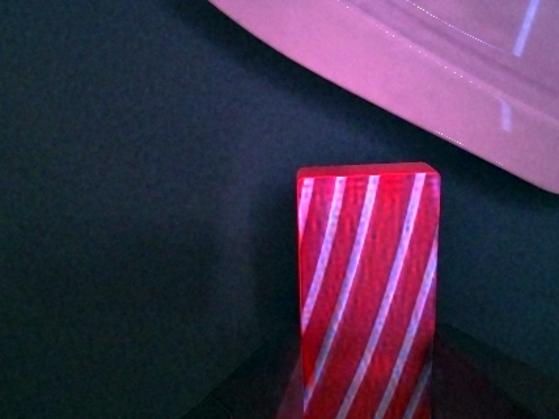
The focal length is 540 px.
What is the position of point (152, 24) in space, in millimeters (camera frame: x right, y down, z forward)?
(-26, -38, 110)

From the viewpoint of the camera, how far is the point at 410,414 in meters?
0.104

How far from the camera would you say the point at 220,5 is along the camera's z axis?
0.098 meters

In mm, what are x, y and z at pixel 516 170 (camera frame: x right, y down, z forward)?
(45, -7, 103)

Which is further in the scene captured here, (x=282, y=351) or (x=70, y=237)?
(x=70, y=237)

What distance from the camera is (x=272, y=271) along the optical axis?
0.123m

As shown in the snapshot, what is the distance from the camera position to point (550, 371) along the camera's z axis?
126mm

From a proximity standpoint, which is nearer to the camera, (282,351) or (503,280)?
(282,351)

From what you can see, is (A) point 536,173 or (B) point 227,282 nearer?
(A) point 536,173

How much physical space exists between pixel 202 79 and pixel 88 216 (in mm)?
40

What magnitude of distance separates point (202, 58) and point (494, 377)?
8.0 centimetres

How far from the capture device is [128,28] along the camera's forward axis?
111mm

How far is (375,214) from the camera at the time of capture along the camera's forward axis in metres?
0.094

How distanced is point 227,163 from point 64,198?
0.123ft

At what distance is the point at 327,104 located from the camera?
0.113m

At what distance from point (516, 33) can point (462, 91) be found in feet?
0.061

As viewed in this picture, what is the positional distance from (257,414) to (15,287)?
0.083 meters

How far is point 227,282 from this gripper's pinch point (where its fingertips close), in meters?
0.033

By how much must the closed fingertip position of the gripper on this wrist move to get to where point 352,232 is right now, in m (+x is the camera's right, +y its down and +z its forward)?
(-0.002, -0.024, -0.014)

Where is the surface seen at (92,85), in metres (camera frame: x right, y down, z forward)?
(-0.039, -0.026, 0.114)

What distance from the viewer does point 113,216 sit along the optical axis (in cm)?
12.1

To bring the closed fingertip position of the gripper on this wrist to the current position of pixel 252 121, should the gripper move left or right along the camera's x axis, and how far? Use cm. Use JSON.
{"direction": "left", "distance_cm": 2.1}

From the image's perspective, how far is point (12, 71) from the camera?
114 millimetres

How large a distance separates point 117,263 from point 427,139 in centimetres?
7.4

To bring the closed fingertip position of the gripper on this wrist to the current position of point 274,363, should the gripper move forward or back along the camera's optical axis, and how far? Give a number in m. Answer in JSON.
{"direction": "back", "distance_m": 0.023}
